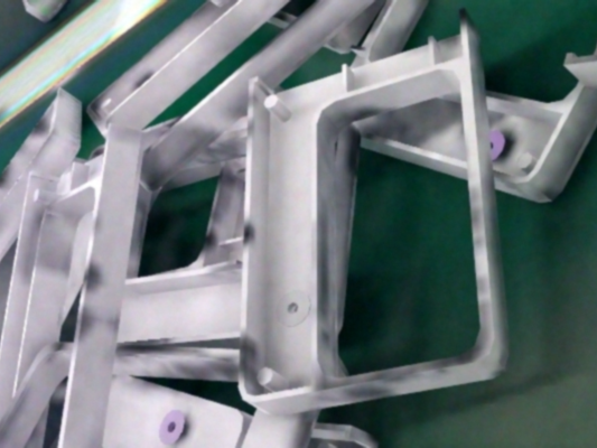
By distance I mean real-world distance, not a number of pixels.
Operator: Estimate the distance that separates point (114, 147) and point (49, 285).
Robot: 5.4 centimetres
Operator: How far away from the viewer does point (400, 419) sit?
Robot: 26.7 centimetres
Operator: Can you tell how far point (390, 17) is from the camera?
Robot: 32.0 centimetres
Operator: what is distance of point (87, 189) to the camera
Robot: 30.5 centimetres
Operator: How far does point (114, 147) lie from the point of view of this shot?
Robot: 29.8 centimetres
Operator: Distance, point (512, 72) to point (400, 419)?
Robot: 9.7 centimetres
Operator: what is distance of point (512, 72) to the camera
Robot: 29.1 centimetres
